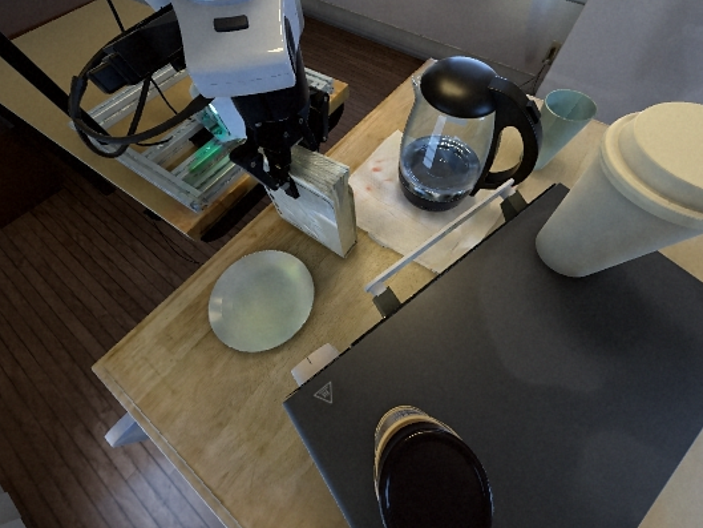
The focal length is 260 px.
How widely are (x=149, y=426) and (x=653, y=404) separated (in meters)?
0.570

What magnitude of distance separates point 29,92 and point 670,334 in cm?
153.3

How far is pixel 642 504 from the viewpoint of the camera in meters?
0.156

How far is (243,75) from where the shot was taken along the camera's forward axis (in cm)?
17.0

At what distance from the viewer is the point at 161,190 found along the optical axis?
0.663m

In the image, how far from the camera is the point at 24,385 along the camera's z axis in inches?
52.62

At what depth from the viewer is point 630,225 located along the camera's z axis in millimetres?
146

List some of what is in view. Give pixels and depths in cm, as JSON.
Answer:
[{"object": "round plate", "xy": [241, 318], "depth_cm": 44.7}, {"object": "white lidded paper cup", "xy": [574, 228], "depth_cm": 18.2}, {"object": "black glass electric kettle", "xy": [448, 116], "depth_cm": 33.7}]

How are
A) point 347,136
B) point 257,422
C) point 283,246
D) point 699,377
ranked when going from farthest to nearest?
point 347,136 > point 283,246 > point 257,422 > point 699,377

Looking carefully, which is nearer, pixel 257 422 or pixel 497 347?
pixel 497 347

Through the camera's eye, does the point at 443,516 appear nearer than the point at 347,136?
Yes

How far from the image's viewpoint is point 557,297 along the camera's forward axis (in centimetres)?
21.6

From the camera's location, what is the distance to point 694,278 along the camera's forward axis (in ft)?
0.687

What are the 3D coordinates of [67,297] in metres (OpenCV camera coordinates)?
(-1.466, 0.173, 1.511)

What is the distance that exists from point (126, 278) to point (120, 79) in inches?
65.03

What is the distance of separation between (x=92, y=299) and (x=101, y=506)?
0.922m

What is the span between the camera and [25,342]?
4.677 feet

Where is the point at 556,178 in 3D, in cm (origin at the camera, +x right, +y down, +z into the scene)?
(43.6, -17.9, 51.1)
